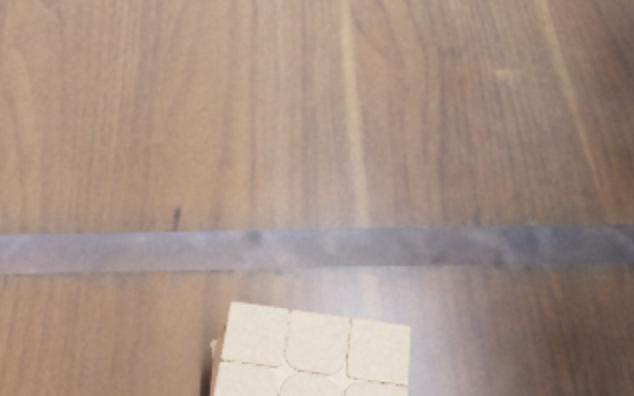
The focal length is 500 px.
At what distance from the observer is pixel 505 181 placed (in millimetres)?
241

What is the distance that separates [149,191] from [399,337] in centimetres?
13.5

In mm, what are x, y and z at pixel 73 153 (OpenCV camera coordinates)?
(-115, -19, 232)

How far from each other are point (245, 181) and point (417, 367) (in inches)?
4.34

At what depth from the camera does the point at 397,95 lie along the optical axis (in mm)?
261

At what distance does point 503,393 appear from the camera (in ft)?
0.633

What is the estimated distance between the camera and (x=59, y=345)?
0.616 feet

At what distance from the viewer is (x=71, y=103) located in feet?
0.805

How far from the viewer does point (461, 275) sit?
0.216 m

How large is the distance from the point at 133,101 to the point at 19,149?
5.7 centimetres

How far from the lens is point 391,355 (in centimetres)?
14.3

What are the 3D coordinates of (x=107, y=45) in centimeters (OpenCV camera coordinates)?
(-10.9, -7.5, 26.5)

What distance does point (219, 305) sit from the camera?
20.1 centimetres

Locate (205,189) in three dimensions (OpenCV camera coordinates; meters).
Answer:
(-0.052, -0.002, 0.228)

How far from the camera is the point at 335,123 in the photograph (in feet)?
0.822
